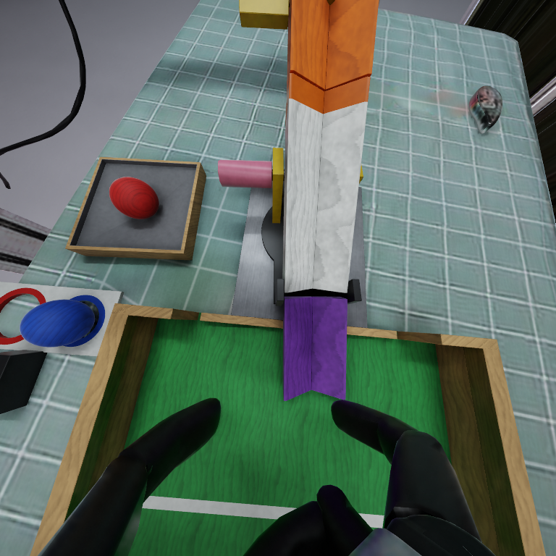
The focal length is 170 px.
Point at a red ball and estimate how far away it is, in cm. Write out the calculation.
Pixel: (145, 203)
Edges: (125, 214), (142, 181)
Apparent size = sqrt((142 - 125)^2 + (214 - 181)^2) = 37 px
Physical size ≈ 4.0 cm
Distance = focal length * physical size / apparent size = 170 * 4.0 / 37 = 18.4 cm
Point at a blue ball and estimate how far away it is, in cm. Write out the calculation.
Pixel: (78, 322)
Edges: (52, 300), (61, 346)
Apparent size = sqrt((61 - 52)^2 + (346 - 300)^2) = 47 px
Physical size ≈ 4.0 cm
Distance = focal length * physical size / apparent size = 170 * 4.0 / 47 = 14.5 cm
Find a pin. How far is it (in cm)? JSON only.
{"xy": [226, 174], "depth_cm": 14.6}
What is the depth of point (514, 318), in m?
0.192
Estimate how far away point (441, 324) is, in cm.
18.7
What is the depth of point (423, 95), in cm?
28.3
